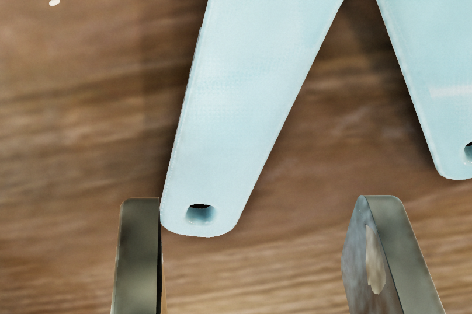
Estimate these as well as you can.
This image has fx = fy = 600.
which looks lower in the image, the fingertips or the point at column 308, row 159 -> the fingertips
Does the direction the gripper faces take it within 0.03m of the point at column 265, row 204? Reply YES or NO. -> NO
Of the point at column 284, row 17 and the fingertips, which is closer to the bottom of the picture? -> the fingertips
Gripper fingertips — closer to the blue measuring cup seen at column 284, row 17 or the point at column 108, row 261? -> the blue measuring cup seen at column 284, row 17
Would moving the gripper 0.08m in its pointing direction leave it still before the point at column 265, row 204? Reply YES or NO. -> NO
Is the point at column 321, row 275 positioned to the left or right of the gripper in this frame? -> right
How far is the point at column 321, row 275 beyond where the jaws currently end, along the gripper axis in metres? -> 0.041m
